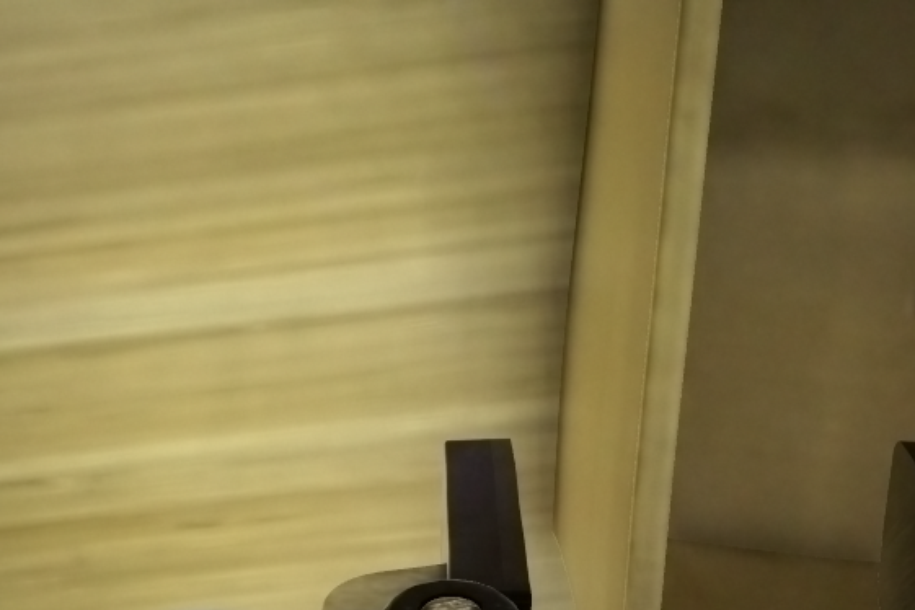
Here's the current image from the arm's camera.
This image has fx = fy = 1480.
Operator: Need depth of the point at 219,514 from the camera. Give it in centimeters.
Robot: Approximately 38.5 centimeters
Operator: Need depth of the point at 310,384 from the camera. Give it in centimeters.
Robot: Approximately 37.4 centimeters
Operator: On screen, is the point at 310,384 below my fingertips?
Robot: No
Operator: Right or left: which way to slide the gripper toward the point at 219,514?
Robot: Left
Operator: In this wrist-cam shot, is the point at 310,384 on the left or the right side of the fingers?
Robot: Left
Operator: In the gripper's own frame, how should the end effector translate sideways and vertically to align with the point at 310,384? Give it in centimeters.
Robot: 5.9 centimeters left / 5.9 centimeters down
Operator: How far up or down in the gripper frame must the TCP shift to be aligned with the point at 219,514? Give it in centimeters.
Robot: 9.5 centimeters down
